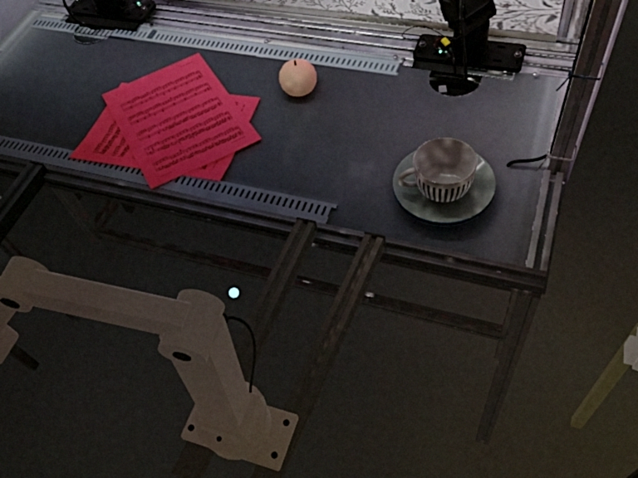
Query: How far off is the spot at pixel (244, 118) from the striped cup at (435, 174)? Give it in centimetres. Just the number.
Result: 37.5
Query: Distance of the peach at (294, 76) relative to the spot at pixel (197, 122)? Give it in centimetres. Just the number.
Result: 19.9
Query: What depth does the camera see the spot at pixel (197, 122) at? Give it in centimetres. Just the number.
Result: 111.5
